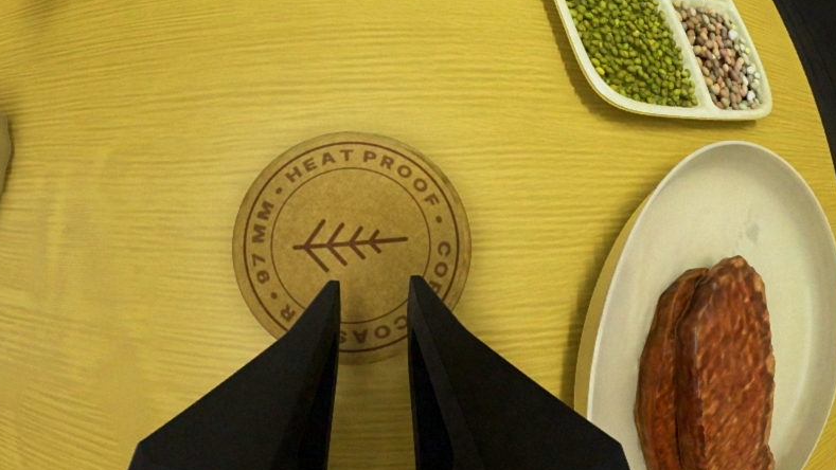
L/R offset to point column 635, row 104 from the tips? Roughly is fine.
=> 12 cm right.
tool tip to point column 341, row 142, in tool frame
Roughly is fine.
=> 1 cm left, 1 cm up, 8 cm forward.
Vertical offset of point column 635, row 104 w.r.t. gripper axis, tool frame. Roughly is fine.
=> 4 cm up.
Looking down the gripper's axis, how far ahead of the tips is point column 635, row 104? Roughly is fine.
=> 8 cm.
